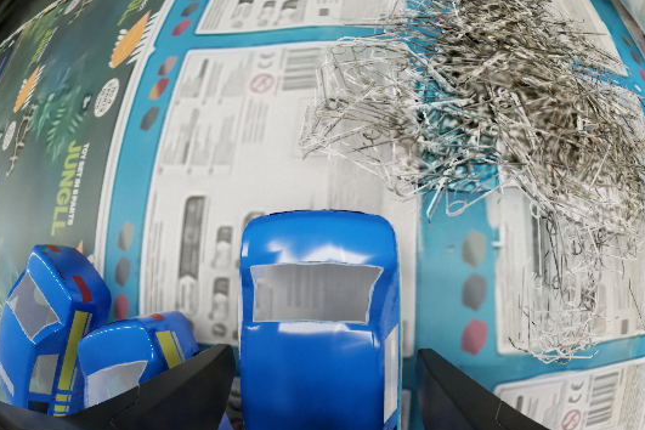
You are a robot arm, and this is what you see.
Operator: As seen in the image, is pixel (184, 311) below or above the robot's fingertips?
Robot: above
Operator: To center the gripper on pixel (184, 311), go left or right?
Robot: left
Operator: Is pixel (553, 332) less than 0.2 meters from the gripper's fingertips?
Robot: yes
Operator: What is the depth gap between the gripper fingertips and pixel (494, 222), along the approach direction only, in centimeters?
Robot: 3 centimeters
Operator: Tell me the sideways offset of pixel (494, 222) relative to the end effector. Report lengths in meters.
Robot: right: 0.06 meters
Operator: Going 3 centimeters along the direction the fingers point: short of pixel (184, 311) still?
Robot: no
